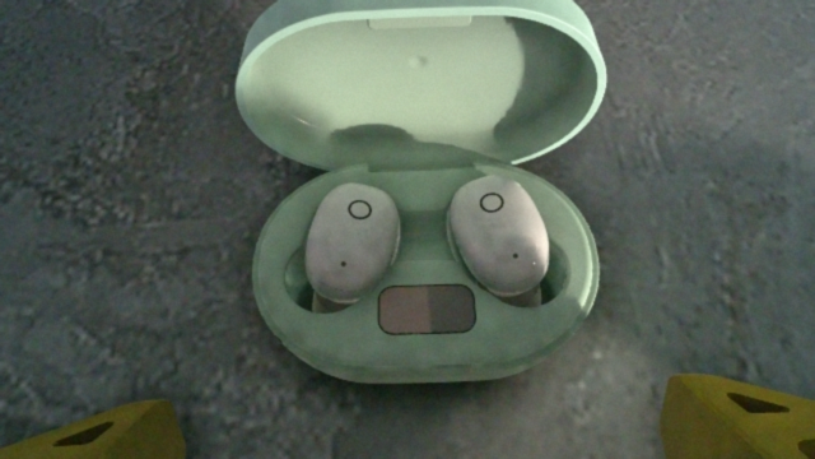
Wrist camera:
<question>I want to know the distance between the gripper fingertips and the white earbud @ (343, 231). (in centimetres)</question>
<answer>3.1</answer>
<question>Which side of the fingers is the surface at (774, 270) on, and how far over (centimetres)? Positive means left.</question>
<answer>-7.2</answer>
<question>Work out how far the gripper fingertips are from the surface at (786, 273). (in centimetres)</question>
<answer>8.0</answer>
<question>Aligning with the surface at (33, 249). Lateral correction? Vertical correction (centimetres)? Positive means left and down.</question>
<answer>(8.0, -0.6)</answer>
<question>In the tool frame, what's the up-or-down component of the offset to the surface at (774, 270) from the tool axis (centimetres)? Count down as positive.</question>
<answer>-0.5</answer>
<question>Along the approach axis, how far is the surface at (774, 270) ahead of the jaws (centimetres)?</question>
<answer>3.1</answer>
